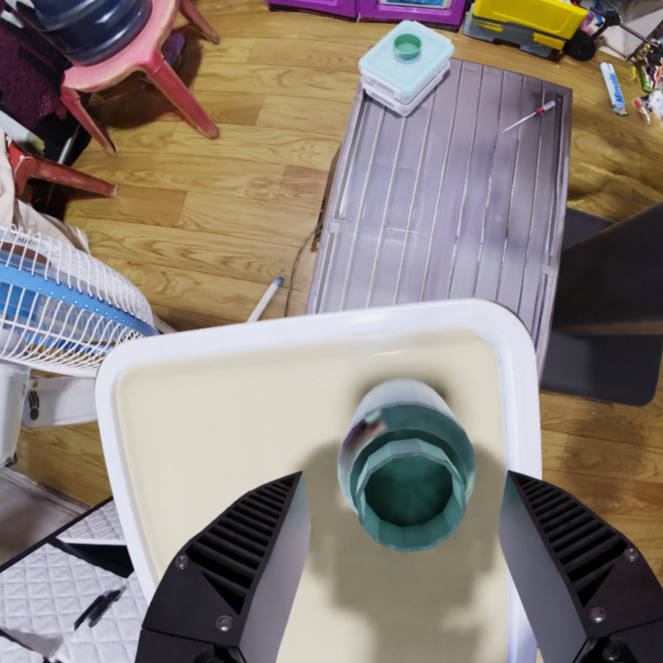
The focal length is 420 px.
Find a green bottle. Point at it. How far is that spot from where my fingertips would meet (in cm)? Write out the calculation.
Where the fingertips would meet: pixel (404, 492), depth ≈ 13.2 cm
Green bottle: pixel (414, 495), depth ≈ 14.0 cm
Forward = object depth - fingertip depth = 14.0 - 13.2 = 0.8 cm
Right of the fingertips ≈ 0.4 cm
Down from the fingertips ≈ 0.4 cm
Straight-line distance = sqrt(forward^2 + right^2 + down^2) = sqrt(0.8^2 + 0.4^2 + 0.4^2) = 1.0 cm
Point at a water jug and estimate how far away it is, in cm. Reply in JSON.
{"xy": [104, 17], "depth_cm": 60.3}
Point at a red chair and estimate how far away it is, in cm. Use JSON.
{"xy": [63, 176], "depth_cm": 91.7}
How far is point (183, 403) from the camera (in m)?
0.230
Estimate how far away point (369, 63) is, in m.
0.486
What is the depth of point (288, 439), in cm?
23.2
